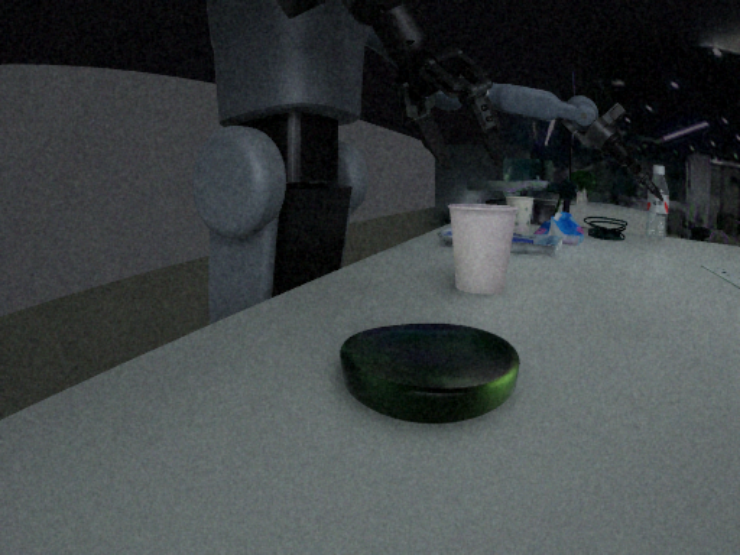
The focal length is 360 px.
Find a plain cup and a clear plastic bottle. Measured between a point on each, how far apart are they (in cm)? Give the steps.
Plain cup: pixel (482, 273), depth ≈ 34.2 cm
Clear plastic bottle: pixel (659, 220), depth ≈ 64.9 cm
Difference in the image plane ≈ 58.7 cm
Depth difference = 64.9 - 34.2 = 30.7 cm
Distance = √(difference in the image plane² + depth difference²) = √(58.7² + 30.7²) = 66.2 cm
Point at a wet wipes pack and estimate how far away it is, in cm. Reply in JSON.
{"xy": [551, 247], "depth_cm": 51.7}
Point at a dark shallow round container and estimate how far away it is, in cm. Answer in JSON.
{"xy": [467, 385], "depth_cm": 16.0}
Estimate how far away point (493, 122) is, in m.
0.267
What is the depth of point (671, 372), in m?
0.169
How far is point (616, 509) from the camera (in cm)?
8.9
